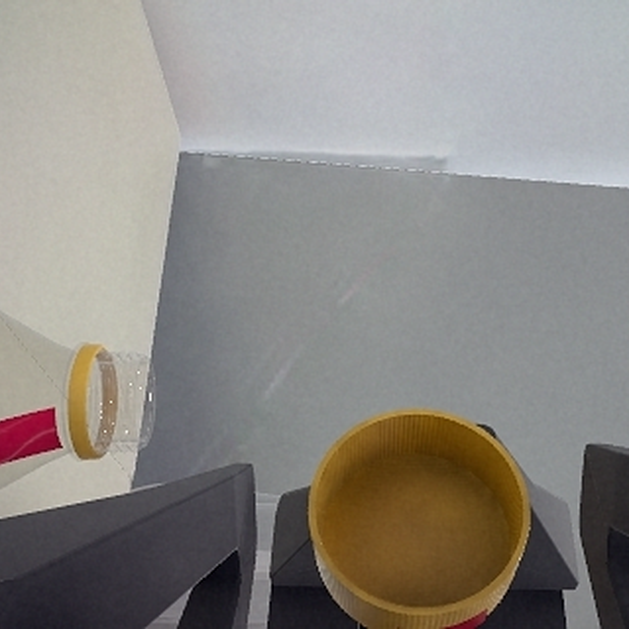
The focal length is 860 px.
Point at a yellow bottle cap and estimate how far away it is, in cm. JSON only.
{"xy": [398, 553], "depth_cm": 12.3}
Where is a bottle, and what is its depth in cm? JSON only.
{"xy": [26, 413], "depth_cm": 21.6}
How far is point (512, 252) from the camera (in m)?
1.020
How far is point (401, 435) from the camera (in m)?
0.128
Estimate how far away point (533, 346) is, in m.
0.965
